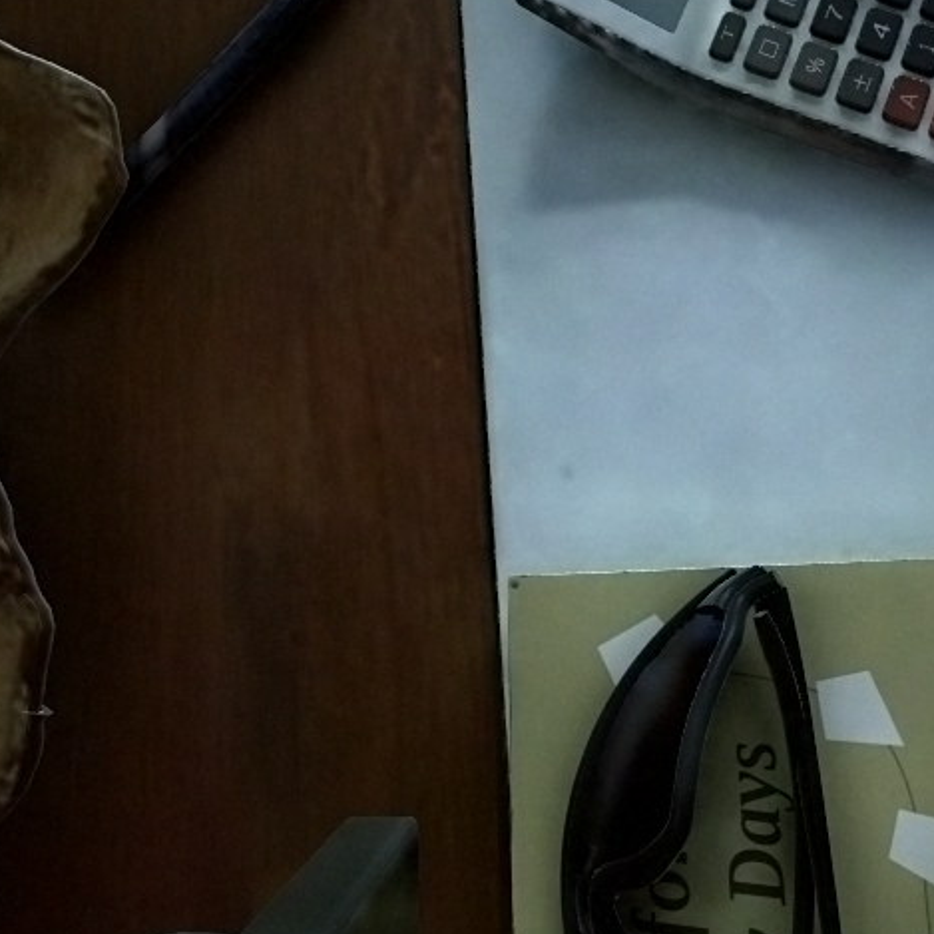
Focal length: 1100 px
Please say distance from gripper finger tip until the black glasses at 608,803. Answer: About 11.5 centimeters
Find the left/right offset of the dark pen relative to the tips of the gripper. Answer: 11.6 centimeters to the left
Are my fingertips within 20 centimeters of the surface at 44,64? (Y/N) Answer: N
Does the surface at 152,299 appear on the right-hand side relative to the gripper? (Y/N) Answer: N
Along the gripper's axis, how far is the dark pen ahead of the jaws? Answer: About 18.8 centimeters
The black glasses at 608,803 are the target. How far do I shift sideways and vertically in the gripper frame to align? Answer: 1.1 centimeters to the left; 1.9 centimeters down
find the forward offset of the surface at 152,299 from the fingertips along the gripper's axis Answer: About 18.7 centimeters
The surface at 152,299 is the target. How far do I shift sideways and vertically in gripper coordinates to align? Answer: 14.0 centimeters to the left; 10.1 centimeters up
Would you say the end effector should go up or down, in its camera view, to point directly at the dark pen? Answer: Up
